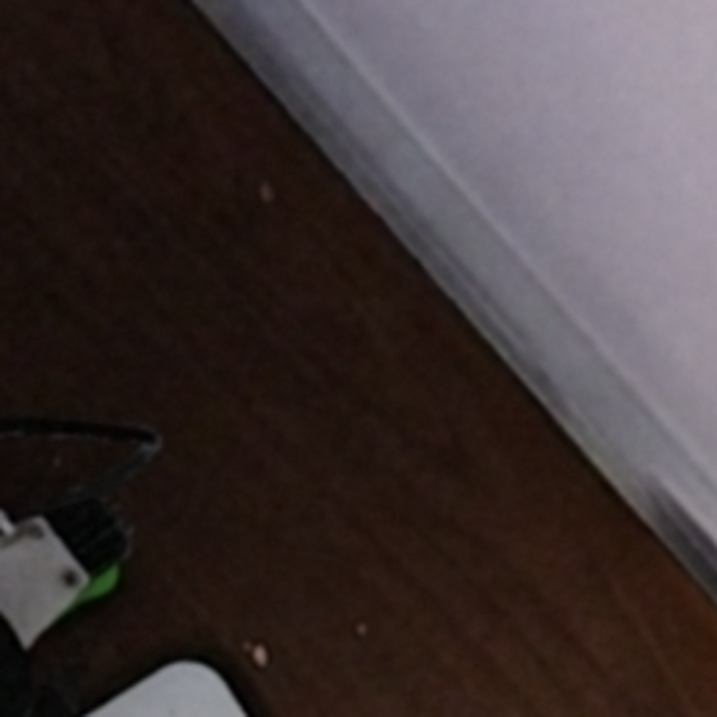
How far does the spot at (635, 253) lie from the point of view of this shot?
1.55 m
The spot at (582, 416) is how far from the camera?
1.69 m
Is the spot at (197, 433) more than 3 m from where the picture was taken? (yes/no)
No
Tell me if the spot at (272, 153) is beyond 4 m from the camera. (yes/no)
No
